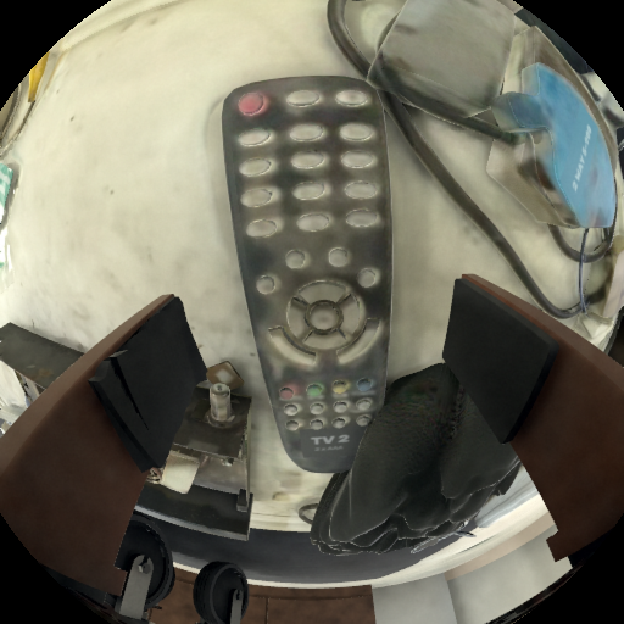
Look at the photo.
The fingertips lie closer to one of the black remote control and the black cable at column 441, row 171: the black remote control.
Counting only the direction the gripper points, the splitter is ahead of the jaw tips by 1.3 cm.
The Euclidean distance from the gripper fingertips to the surface at column 580, row 263 is 16.4 cm.
The gripper is lined up with the surface at column 224, row 375 once it moves 4.6 cm to the left and 4.7 cm down.
Aligning the fingers with the splitter, as seen in the wrist camera, takes a vertical move of 6.2 cm up.
Expressed in the hand's own frame, the displacement to the surface at column 306, row 463 is 0.6 cm to the left, 10.1 cm down and 2.4 cm forward.
Along where the gripper points, the separation between its tips and the surface at column 224, row 375 is 3.8 cm.
